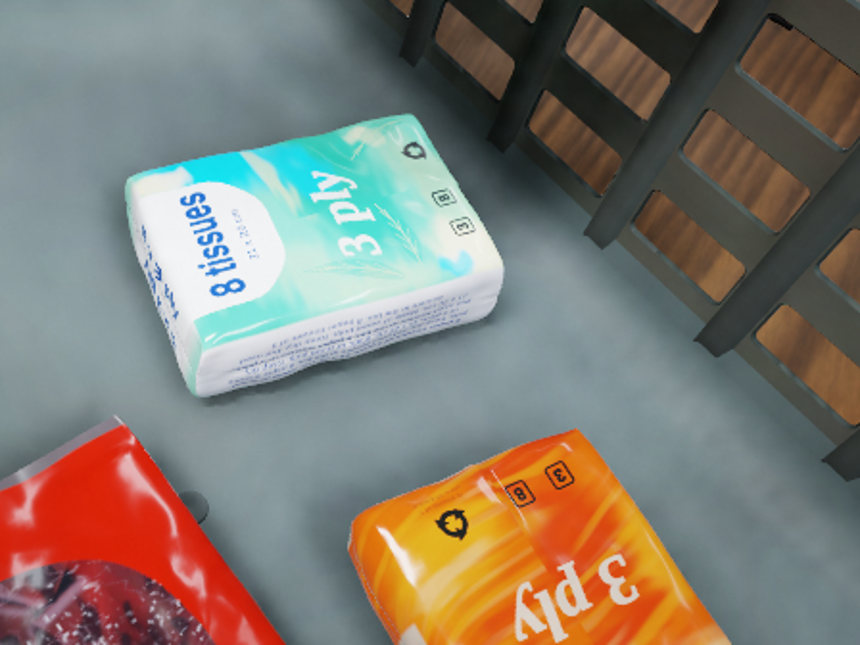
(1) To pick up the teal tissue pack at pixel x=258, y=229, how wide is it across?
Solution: approximately 7.3 centimeters
